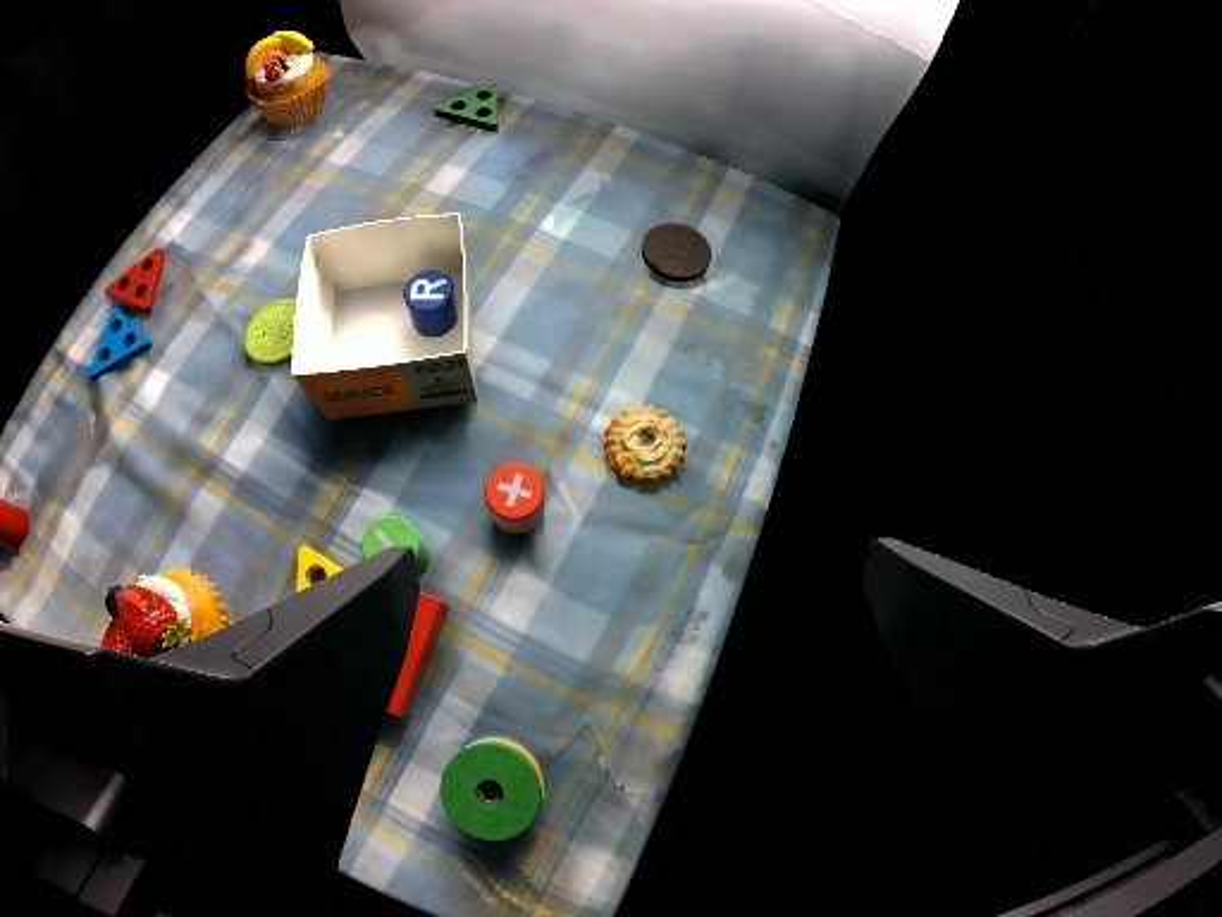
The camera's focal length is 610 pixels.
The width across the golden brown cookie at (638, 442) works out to 44 mm.
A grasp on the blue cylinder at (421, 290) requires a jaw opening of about 26 mm.
